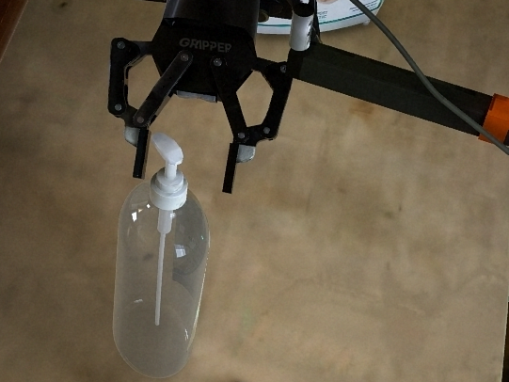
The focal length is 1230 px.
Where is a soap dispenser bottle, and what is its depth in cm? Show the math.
Position in the image: (145, 264)
Edge pixels: (115, 276), (204, 281)
Apparent span = sqrt((204 - 115)^2 + (281 - 276)^2) = 89 px
Actual span: about 7.7 cm
Distance from the camera = focal length * actual span / apparent span = 1230 * 7.7 / 89 = 106.4 cm
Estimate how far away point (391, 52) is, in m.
1.376
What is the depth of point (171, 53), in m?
0.936
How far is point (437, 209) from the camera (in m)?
1.242
